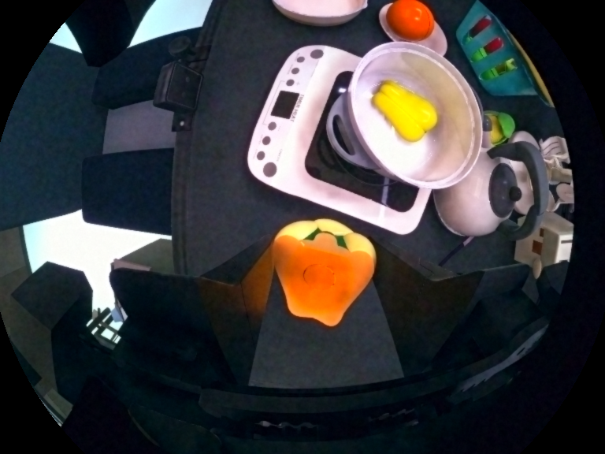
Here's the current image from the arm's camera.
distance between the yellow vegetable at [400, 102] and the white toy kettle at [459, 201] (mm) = 116
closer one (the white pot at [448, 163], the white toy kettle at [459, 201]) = white pot
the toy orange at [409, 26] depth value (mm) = 140
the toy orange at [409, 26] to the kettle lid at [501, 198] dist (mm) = 204
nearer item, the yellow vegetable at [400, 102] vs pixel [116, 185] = yellow vegetable at [400, 102]
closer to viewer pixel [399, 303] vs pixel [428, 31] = pixel [399, 303]
